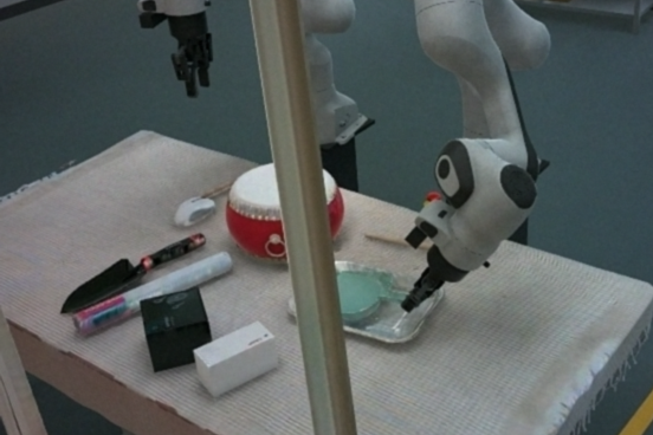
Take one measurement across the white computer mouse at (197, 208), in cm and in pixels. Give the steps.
Actual size ≈ 9.6 cm
Edge pixels: (174, 220), (212, 201)
Apparent size = √((212 - 174)² + (220 - 201)²) = 42 px
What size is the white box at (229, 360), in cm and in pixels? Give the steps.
Actual size ≈ 13.5 cm
Edge pixels: (198, 376), (274, 339)
Apparent size = √((274 - 198)² + (376 - 339)²) = 85 px
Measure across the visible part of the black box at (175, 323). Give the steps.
Actual size ≈ 13.0 cm
Edge pixels: (168, 294), (186, 365)
Apparent size = √((186 - 168)² + (365 - 294)²) = 73 px
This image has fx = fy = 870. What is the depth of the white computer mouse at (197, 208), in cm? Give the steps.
Distance from the camera = focal length · actual size / apparent size = 870 · 9.6 / 42 = 198.9 cm
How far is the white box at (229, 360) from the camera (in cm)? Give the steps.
Distance from the camera = focal length · actual size / apparent size = 870 · 13.5 / 85 = 138.2 cm
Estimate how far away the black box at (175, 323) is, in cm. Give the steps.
Distance from the camera = focal length · actual size / apparent size = 870 · 13.0 / 73 = 154.9 cm
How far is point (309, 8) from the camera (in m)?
2.014
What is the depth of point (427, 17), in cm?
138.9
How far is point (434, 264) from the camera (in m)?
1.419
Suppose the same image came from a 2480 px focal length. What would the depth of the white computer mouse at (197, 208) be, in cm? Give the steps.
Distance from the camera = focal length · actual size / apparent size = 2480 · 9.6 / 42 = 566.9 cm
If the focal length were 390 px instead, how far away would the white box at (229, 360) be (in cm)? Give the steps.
Distance from the camera = focal length · actual size / apparent size = 390 · 13.5 / 85 = 61.9 cm
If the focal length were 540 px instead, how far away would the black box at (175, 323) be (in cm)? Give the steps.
Distance from the camera = focal length · actual size / apparent size = 540 · 13.0 / 73 = 96.2 cm
